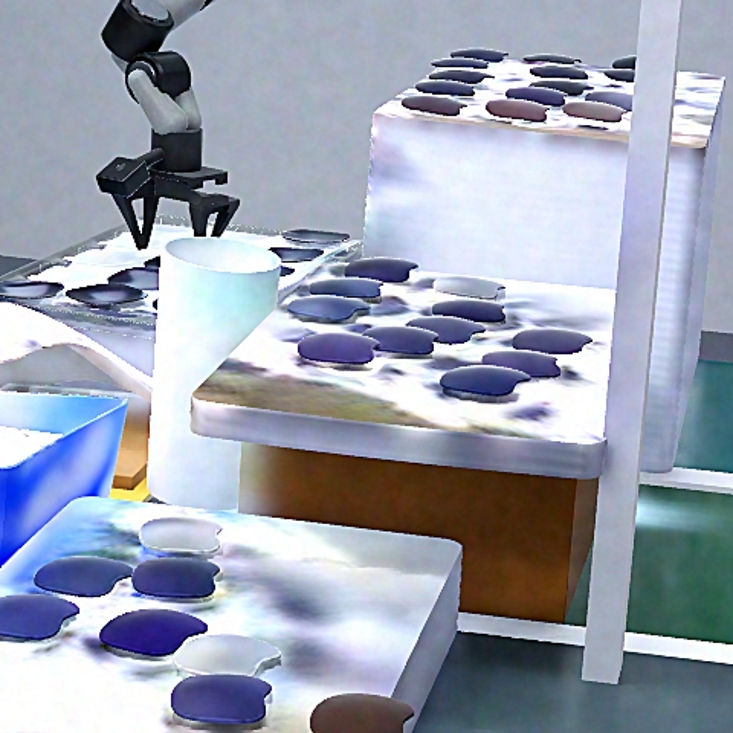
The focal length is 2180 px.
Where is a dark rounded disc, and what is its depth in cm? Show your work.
Pixel: (478, 307)
Opposite edges: (432, 310), (502, 310)
Size in pixels = 502 - 432 = 70 px
True size ≈ 6.2 cm
Depth = focal length · true size / size in pixels = 2180 · 6.2 / 70 = 193.1 cm
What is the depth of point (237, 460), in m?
1.960
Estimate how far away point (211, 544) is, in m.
1.668
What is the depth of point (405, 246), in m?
2.134
